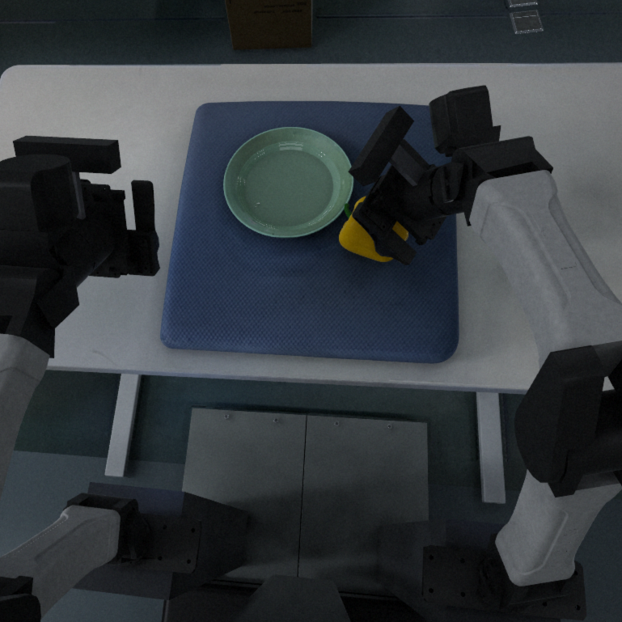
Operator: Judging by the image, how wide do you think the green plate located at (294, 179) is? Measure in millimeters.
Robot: About 201 millimetres.
